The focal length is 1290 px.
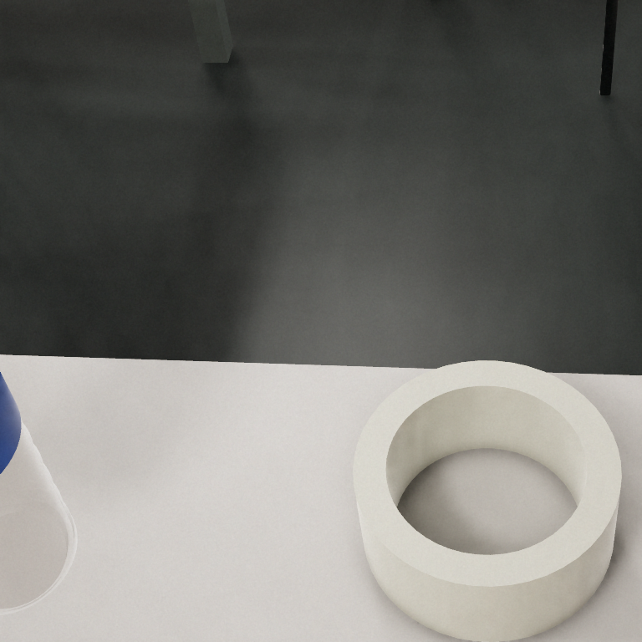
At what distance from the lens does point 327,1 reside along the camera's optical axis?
2.01 meters

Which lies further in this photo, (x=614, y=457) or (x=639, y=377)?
(x=639, y=377)

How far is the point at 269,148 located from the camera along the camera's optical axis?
180.8 centimetres

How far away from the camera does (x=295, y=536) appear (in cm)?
54.8

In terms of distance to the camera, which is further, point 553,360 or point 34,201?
point 34,201

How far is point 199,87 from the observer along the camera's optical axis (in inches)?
75.14

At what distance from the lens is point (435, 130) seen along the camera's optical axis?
1793 mm

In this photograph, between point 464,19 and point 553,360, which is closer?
point 553,360

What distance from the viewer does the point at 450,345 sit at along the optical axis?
1551mm

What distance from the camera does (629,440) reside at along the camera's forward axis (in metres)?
0.56

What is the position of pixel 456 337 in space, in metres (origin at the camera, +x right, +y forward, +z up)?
(0.164, 1.559, -0.020)

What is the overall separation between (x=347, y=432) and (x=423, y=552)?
105 millimetres

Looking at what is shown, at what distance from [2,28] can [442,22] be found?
70.0 cm

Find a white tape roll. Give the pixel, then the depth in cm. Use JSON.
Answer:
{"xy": [546, 584], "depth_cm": 47.7}

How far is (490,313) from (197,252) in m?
0.40

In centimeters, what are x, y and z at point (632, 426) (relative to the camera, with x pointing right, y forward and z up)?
(13.6, 56.4, -4.6)

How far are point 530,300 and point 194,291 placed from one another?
42.5 cm

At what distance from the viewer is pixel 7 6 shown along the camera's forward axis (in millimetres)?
2091
